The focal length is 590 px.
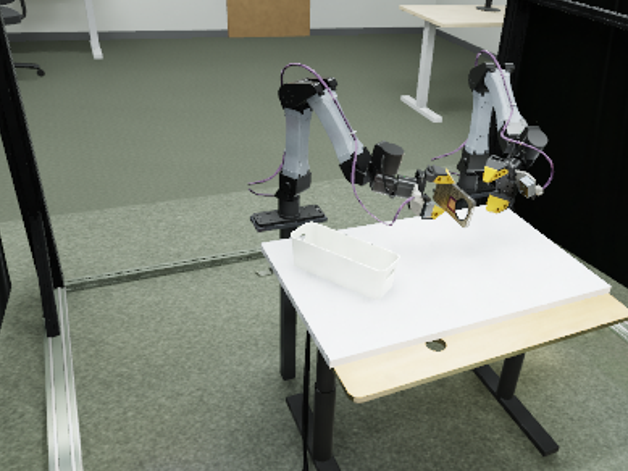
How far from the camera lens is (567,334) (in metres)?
1.371

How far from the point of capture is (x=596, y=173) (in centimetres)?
248.5

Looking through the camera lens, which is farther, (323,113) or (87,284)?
(87,284)

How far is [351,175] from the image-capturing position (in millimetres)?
1501

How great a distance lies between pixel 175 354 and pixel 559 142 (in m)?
1.886

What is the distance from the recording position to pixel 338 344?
130.4cm

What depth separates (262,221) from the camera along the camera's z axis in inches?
67.26

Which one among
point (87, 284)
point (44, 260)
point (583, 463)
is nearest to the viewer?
point (583, 463)

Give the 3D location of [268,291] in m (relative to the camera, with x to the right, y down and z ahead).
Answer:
(-0.183, 0.234, 2.531)

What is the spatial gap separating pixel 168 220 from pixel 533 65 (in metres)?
1.906

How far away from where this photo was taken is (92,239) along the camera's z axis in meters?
2.863

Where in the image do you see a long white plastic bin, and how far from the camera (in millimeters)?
(341, 252), 1553 millimeters

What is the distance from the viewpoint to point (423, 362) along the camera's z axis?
1287mm

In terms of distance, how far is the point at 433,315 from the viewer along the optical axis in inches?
54.91

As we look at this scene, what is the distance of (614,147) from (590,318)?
1251mm

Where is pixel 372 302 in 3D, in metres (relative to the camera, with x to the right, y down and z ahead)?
(0.143, 0.163, 1.435)

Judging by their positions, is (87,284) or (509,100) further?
(87,284)

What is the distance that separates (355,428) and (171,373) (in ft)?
2.198
